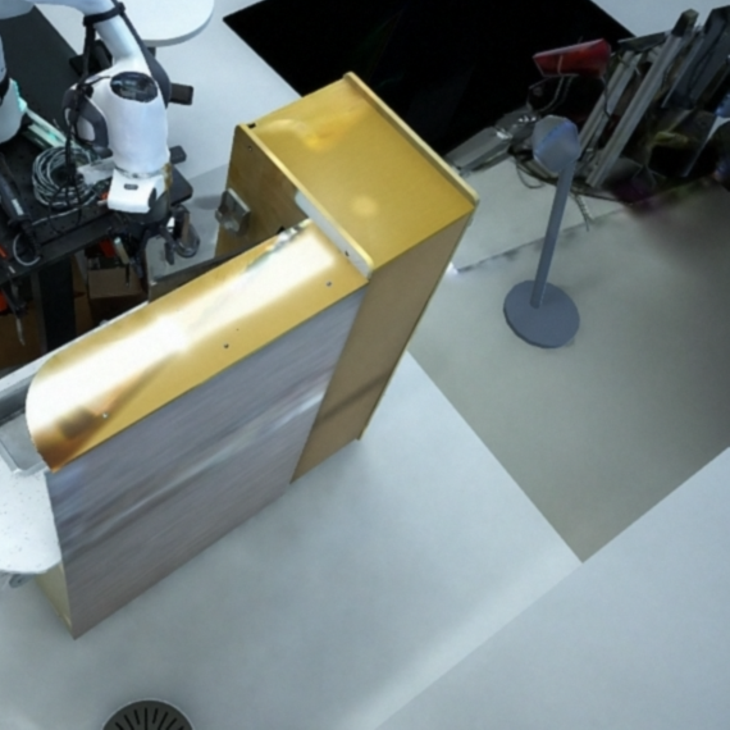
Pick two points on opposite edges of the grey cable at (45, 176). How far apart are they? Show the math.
Actual size ≈ 12.0 cm
Endpoints: (39, 200), (53, 147)
Apparent size = √((53 − 39)² + (200 − 147)²) = 55 px
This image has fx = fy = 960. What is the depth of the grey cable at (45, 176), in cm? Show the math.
Distance = focal length × actual size / apparent size = 960 × 12.0 / 55 = 209.5 cm
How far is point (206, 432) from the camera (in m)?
1.720
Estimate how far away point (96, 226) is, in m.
1.977
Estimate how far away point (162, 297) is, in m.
1.583
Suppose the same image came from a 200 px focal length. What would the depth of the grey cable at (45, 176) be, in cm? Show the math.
Distance = focal length × actual size / apparent size = 200 × 12.0 / 55 = 43.6 cm
